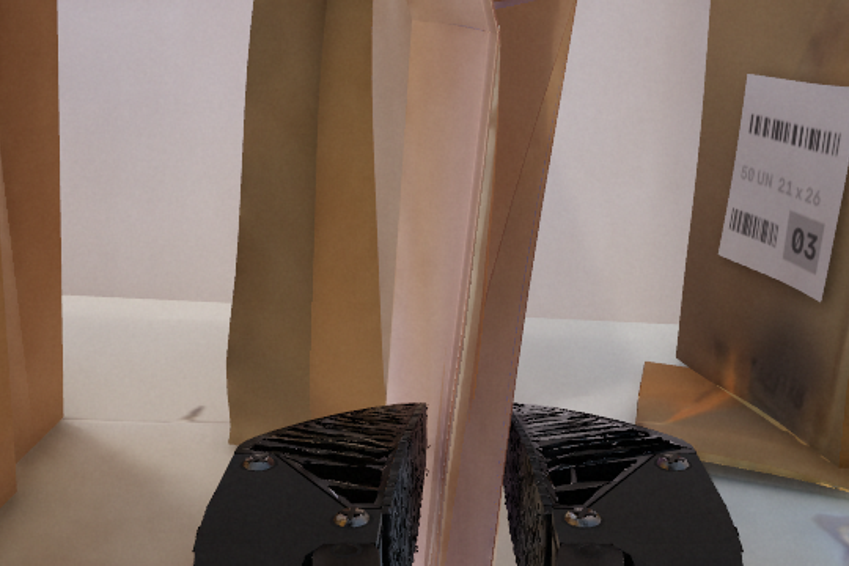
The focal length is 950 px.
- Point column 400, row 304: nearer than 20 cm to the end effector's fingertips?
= yes
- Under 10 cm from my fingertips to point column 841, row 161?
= no
